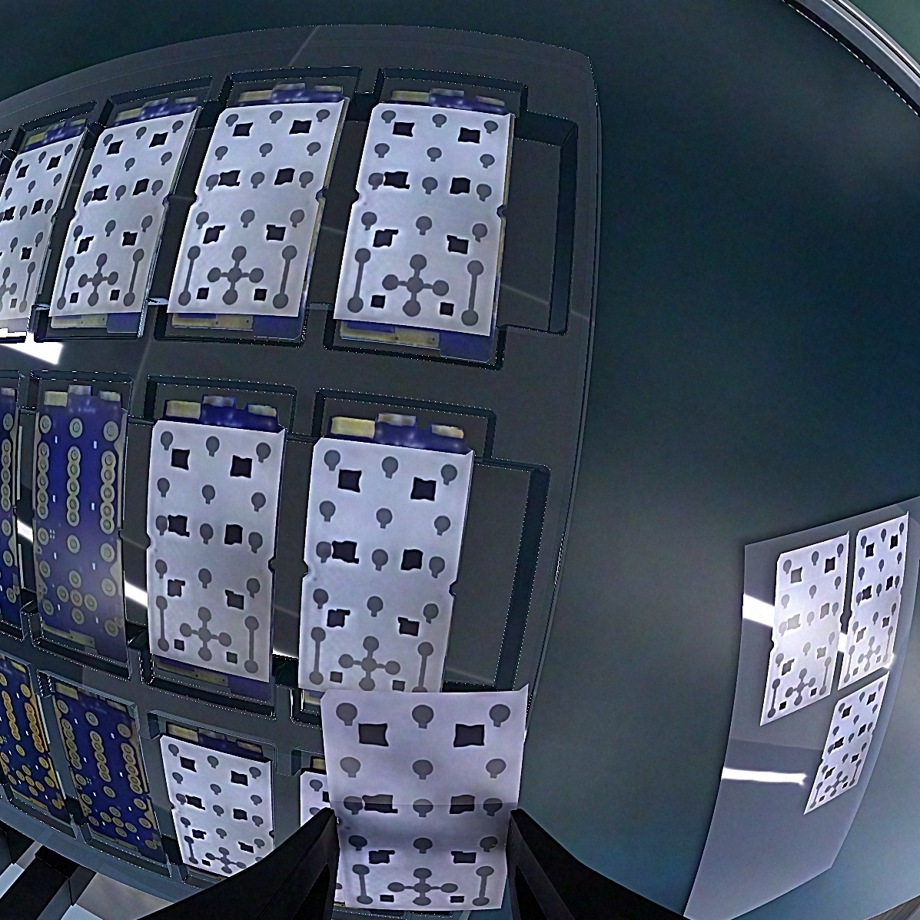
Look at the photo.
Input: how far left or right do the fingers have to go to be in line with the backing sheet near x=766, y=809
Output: right: 16.8 cm
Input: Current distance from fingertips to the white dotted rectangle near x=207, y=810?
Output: roughly 10.5 cm
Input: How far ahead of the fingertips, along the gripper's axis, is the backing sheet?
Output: roughly 5.4 cm
